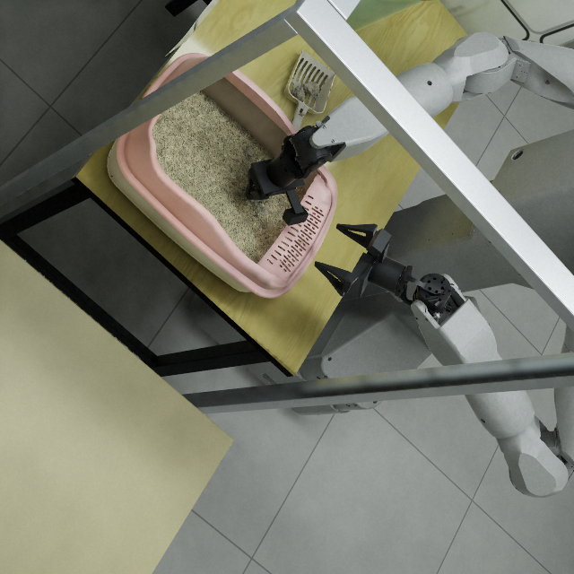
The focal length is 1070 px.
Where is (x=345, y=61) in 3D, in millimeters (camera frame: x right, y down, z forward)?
(73, -278, 1323)

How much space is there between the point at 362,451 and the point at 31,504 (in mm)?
1529

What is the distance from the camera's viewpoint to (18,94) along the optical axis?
2.767 meters

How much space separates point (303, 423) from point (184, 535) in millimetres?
494

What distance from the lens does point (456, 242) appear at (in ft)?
7.515

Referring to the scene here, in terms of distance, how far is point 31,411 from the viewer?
1888 millimetres

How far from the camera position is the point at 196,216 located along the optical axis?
196.0 centimetres

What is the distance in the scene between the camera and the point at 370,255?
203.0 cm

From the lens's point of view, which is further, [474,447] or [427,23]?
[474,447]

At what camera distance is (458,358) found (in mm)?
1967

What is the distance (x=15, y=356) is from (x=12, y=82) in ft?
3.655

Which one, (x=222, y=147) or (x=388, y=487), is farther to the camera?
(x=388, y=487)

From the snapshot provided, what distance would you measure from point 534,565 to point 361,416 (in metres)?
0.865

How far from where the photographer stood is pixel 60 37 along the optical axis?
9.369 ft

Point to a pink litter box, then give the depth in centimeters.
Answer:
(145, 186), 195.5 centimeters

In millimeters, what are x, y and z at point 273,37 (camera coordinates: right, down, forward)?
(-16, -314, 1348)

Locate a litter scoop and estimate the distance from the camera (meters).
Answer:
(323,97), 2.332 meters

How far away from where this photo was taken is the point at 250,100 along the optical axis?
6.905 ft

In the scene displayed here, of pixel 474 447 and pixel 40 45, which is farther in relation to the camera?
pixel 474 447
